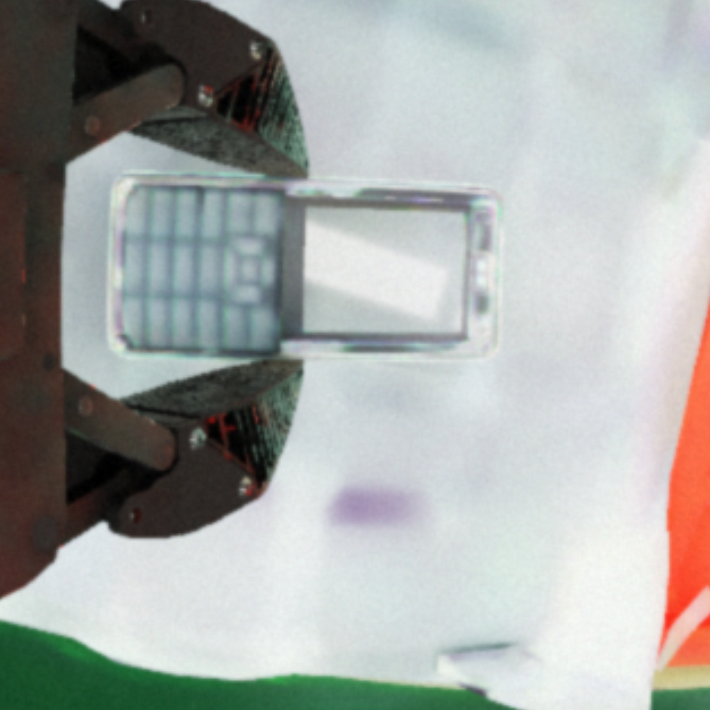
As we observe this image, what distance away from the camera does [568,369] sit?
0.895 ft

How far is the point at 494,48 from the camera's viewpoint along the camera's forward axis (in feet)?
0.805

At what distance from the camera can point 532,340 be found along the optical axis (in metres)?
0.268

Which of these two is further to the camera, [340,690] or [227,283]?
[340,690]

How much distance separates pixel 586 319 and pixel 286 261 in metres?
0.137

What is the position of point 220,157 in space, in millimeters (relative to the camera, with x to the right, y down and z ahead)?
(-37, -51, 172)

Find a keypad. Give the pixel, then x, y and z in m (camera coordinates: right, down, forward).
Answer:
[193,301], at (-0.050, -0.015, 0.202)

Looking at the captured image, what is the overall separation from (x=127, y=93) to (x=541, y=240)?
0.635ft

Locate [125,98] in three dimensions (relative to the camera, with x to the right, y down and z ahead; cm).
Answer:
(-4.2, -4.3, 10.8)

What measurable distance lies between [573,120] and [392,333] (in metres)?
0.127

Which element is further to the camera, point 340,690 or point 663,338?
point 340,690

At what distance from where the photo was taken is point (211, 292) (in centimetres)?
20.2

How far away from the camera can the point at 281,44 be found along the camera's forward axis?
0.234 meters

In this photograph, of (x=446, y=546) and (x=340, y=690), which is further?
(x=340, y=690)

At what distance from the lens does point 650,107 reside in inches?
10.18

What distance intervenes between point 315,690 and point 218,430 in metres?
0.225

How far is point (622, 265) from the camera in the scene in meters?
0.269

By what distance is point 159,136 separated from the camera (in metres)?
0.150
